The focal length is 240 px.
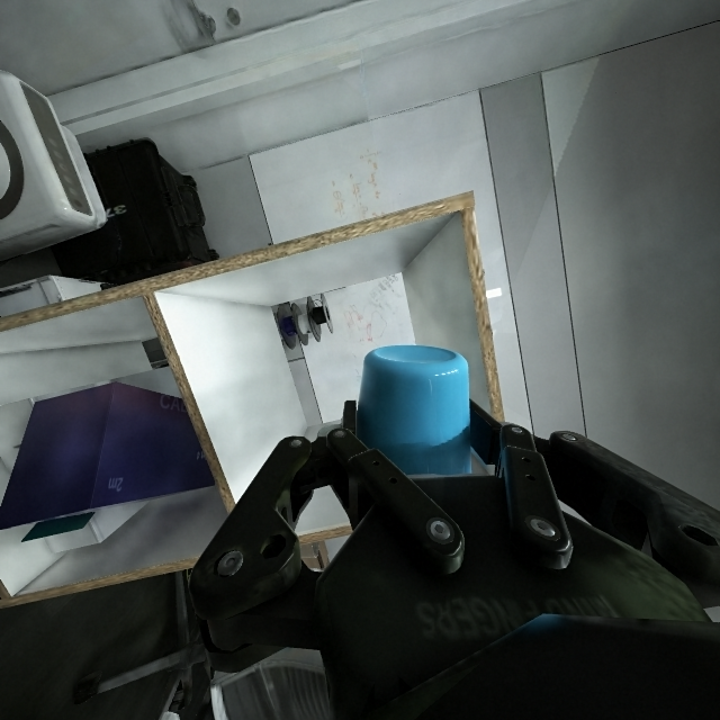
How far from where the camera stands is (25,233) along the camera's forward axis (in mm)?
768

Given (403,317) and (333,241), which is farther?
(403,317)

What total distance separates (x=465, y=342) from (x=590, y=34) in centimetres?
185.9

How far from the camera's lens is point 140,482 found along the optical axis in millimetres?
284

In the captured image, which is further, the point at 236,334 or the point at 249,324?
the point at 249,324

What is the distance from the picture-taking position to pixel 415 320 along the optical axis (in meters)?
0.471

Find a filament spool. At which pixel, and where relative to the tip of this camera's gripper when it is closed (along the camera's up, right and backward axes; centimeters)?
(302, 330), offset (17.2, -30.0, -94.6)

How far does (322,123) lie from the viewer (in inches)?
45.68

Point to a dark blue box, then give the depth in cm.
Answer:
(100,453), 25.3 cm

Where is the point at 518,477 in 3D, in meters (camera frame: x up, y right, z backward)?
(-0.036, 0.049, -0.073)

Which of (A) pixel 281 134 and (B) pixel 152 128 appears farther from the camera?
(A) pixel 281 134

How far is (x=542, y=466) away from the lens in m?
0.078

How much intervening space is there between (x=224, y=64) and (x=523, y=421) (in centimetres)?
214.3

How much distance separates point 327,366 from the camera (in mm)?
1378

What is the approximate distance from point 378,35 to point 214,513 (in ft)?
5.062

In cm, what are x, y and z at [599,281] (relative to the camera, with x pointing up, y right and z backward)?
(42.7, 130.6, -129.6)

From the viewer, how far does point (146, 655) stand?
106.0cm

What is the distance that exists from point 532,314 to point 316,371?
1260 mm

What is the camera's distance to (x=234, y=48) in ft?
2.878
